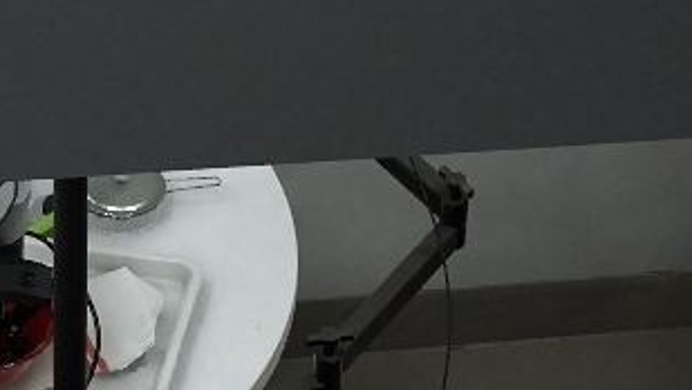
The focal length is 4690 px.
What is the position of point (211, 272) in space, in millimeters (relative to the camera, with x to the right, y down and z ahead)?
(-141, 81, 4918)

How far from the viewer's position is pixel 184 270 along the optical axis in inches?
192.27

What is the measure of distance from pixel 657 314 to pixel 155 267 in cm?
122.0

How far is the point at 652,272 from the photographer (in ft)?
19.40

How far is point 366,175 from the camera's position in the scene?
5.74 m

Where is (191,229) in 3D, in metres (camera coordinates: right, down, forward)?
(-0.164, 0.037, 4.971)

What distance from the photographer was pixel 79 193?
368.2 cm

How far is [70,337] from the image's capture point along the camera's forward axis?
3.77 meters

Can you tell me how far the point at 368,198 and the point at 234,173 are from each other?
28.73 inches

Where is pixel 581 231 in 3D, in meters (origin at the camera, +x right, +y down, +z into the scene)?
(0.292, 0.046, 5.853)

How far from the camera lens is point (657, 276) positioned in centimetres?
591.6

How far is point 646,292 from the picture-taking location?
5.93 metres

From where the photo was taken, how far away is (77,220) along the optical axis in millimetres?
3698

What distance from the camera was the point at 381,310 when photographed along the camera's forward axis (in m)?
4.02
